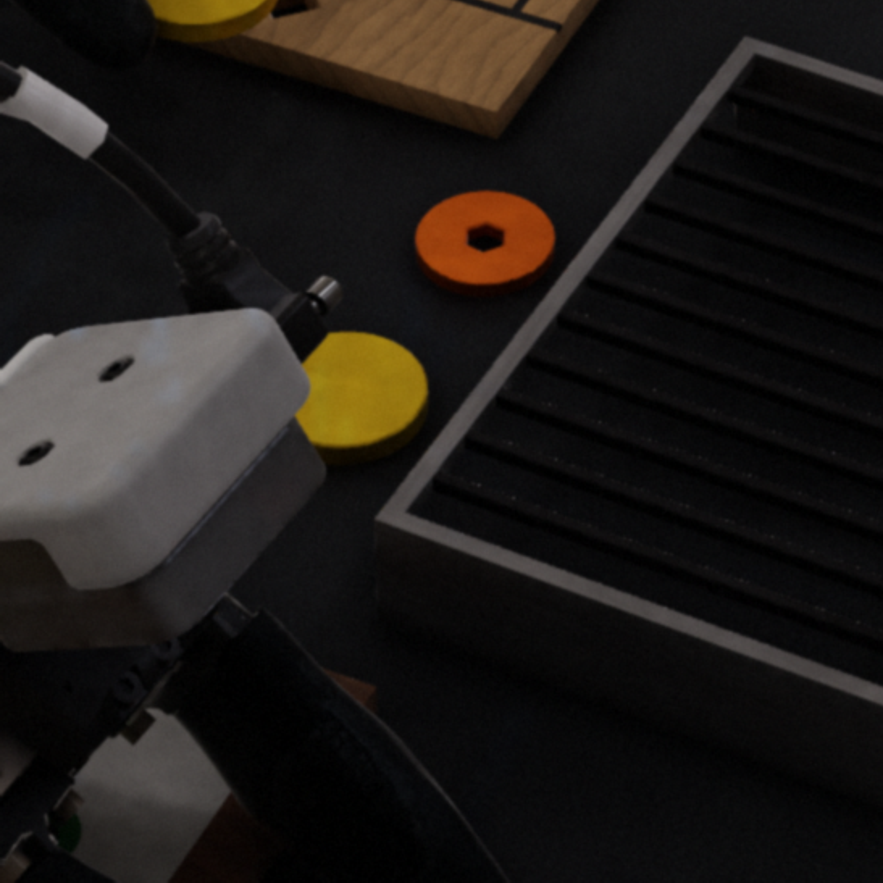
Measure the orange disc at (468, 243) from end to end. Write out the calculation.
Physical size ≈ 2.6 cm
Edge pixels: (415, 243), (554, 243)
Size in pixels = 554 - 415 = 139 px
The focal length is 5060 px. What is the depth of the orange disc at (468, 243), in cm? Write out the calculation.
Depth = focal length * physical size / size in pixels = 5060 * 2.6 / 139 = 94.6 cm
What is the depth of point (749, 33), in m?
1.01
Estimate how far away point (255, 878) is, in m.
0.82
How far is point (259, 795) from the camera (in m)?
0.81
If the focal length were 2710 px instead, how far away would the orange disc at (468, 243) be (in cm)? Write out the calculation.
Depth = focal length * physical size / size in pixels = 2710 * 2.6 / 139 = 50.7 cm
